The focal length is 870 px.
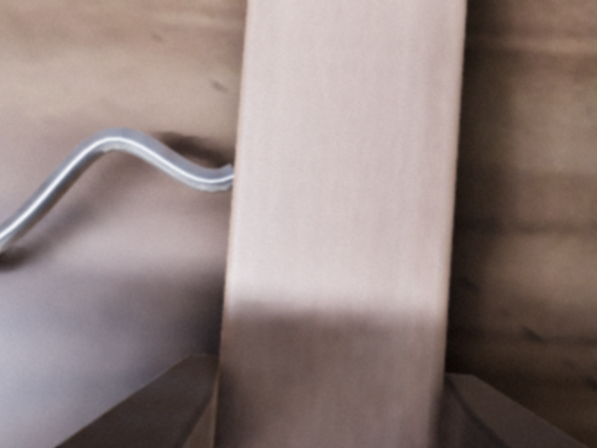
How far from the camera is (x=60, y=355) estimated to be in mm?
125

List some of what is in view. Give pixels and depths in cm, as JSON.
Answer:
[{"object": "light wooden bar", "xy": [369, 221], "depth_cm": 10.7}]

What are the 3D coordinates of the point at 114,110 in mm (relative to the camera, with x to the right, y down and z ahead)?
(-27, -17, 127)

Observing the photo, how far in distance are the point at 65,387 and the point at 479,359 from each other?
0.06 m

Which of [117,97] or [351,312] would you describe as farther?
[117,97]

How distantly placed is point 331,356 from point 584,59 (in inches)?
2.36

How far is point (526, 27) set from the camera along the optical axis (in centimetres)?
13.0

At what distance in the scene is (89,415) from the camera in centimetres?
12.4

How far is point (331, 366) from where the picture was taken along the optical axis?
0.11m

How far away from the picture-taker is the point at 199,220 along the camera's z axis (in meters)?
0.13

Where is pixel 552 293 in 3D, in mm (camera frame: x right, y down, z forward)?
(37, 10, 128)

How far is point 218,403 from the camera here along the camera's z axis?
10.6 cm

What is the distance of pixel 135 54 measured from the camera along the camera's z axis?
5.01 inches

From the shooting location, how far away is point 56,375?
0.12 meters

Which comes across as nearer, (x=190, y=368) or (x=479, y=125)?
(x=190, y=368)

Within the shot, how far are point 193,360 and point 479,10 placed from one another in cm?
6.7
